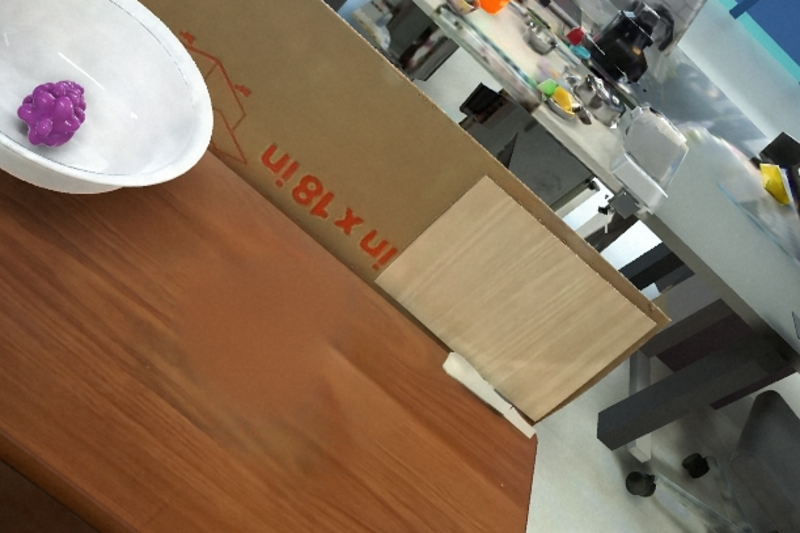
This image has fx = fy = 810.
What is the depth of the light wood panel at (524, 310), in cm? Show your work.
True size ~ 21.4 cm
Edge pixels: (429, 226), (596, 374)
Size in the image = sqrt((596 - 429)**2 + (374 - 226)**2) = 223 px
Distance from the camera = focal length * true size / size in the image = 810 * 21.4 / 223 = 77.7 cm
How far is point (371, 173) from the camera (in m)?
0.735
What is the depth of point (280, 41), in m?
0.698
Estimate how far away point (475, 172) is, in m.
0.715
